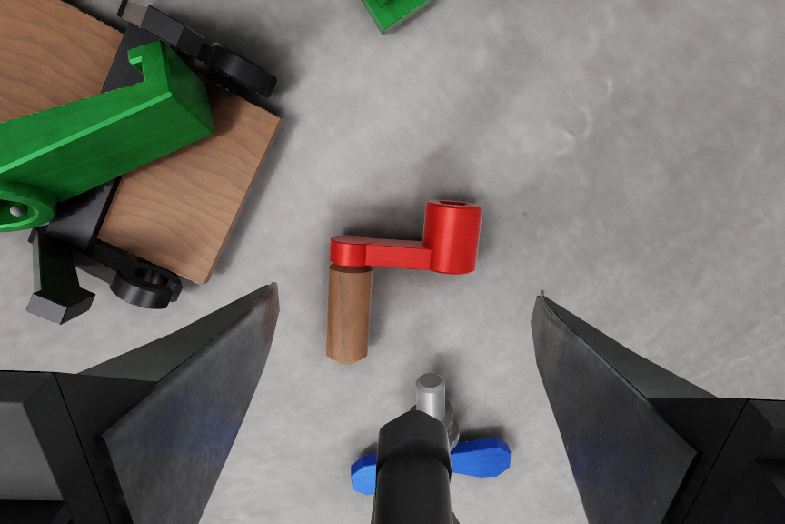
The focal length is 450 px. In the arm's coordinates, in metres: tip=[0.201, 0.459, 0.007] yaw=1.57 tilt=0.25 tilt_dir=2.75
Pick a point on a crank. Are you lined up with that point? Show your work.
Crank: at (445, 254)
Going straight down, the gripper lands at: (394, 262)
Gap right in the picture ~ 0.017 m
Gap up in the picture ~ 0.010 m
Picture right, in the arm's axes = (cos(yaw), sin(yaw)) = (cos(1.57), sin(1.57)) = (0.001, 1.000)
Picture up, in the arm's axes = (-sin(yaw), cos(yaw)) = (-1.000, 0.001)
Move = gap right * picture right + gap up * picture up = 0.017 * (0.001, 1.000) + 0.010 * (-1.000, 0.001) = (-0.010, 0.017) m
Goal = tip + move = (0.201, 0.459) + (-0.010, 0.017) = (0.191, 0.476) m
Distance to move = sqrt((-0.010)**2 + 0.017**2) = 0.01972 m
Lined up (within 0.02 m)? 0.01972 < 0.02, so yes
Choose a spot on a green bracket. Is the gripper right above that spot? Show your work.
Green bracket: at (73, 153)
Going straight down, the gripper lands at: (394, 262)
Gap right in the picture ~ -0.097 m
Gap up in the picture ~ 0.039 m
Picture right, in the arm's axes = (cos(yaw), sin(yaw)) = (cos(1.57), sin(1.57)) = (0.001, 1.000)
Picture up, in the arm's axes = (-sin(yaw), cos(yaw)) = (-1.000, 0.001)
Move = gap right * picture right + gap up * picture up = -0.097 * (0.001, 1.000) + 0.039 * (-1.000, 0.001) = (-0.039, -0.097) m
Goal = tip + move = (0.201, 0.459) + (-0.039, -0.097) = (0.162, 0.362) m
Distance to move = sqrt((-0.039)**2 + (-0.097)**2) = 0.105 m
Lined up (within 0.02 m)? 0.105 >= 0.02, so no
